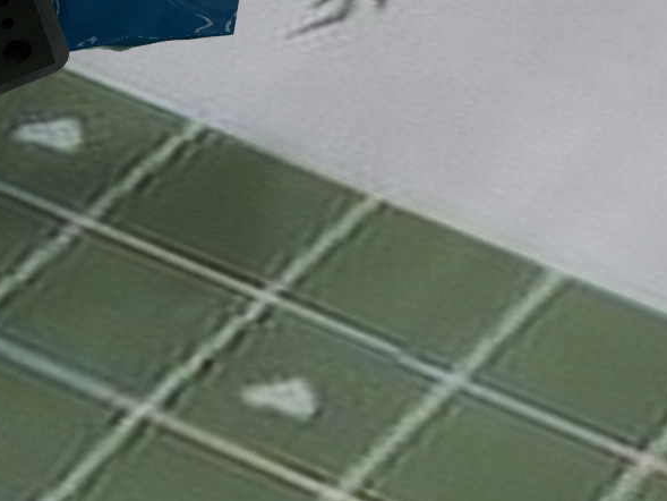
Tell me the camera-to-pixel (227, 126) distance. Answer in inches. about 39.6 inches
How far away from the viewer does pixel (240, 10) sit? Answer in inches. about 41.2 inches
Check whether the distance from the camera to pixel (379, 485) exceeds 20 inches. yes
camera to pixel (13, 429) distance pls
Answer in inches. about 35.7 inches
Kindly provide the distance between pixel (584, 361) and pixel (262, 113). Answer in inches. about 4.5 inches
